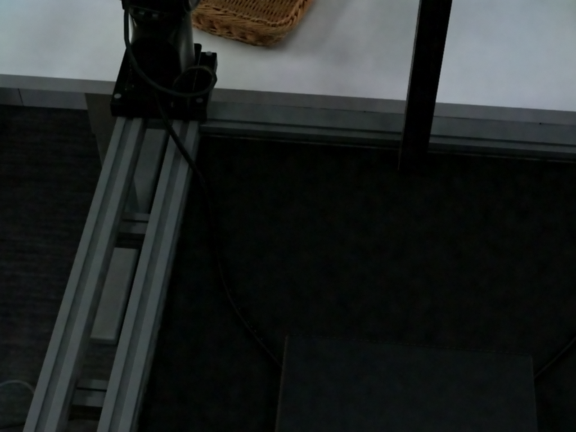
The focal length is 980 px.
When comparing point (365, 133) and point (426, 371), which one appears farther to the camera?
point (365, 133)

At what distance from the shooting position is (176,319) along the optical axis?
1014 millimetres

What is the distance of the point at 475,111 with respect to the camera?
50.49 inches

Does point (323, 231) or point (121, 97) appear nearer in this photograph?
point (323, 231)

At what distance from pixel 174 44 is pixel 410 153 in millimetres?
296

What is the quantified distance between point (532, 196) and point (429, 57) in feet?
0.740

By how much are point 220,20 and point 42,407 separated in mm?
604

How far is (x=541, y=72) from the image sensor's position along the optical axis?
1.315 m

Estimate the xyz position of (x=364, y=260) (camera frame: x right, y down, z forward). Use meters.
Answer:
(0.083, 0.048, 1.066)

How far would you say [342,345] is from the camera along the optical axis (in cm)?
91.2

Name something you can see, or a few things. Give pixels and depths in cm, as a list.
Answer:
- black wire (250, 327): 99.8 cm

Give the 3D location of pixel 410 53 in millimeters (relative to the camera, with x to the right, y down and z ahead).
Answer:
(168, -224, 1340)

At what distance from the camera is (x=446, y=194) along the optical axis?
112.9 cm

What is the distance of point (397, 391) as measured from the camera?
2.890 ft

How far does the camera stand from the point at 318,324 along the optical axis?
1010 mm

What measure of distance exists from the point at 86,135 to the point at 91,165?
99 millimetres

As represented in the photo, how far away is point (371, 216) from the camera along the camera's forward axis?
110.6 centimetres

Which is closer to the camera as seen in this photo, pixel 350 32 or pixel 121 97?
pixel 121 97
